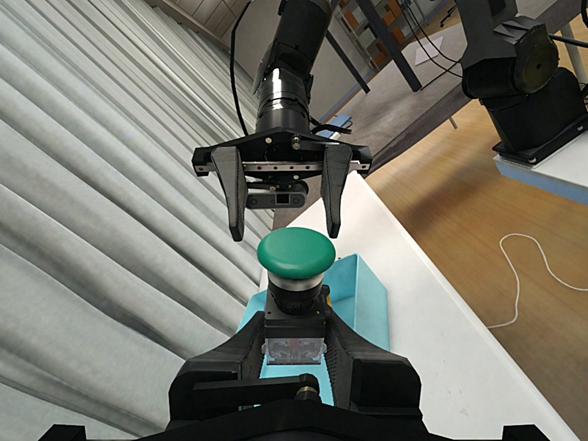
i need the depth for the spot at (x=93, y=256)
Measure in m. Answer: 0.433 metres
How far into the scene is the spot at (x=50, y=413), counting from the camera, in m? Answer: 0.292 metres
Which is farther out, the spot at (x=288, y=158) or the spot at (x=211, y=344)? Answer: The spot at (x=211, y=344)
